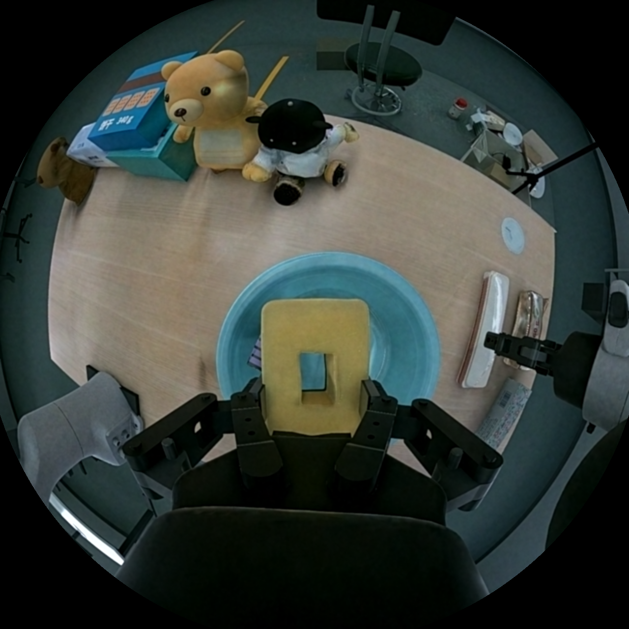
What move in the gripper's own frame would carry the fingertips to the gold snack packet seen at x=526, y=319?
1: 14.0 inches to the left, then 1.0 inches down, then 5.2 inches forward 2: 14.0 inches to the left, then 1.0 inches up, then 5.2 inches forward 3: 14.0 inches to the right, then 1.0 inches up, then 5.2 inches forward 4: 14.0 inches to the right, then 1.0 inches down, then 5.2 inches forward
3
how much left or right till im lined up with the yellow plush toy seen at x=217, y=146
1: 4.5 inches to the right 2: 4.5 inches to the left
2
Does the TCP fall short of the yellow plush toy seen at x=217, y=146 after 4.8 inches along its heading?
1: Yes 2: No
2
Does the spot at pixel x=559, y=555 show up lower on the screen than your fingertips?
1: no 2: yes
2
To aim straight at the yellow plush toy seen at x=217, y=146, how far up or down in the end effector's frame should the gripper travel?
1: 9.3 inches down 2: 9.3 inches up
2
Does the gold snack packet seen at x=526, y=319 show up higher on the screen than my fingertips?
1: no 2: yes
2
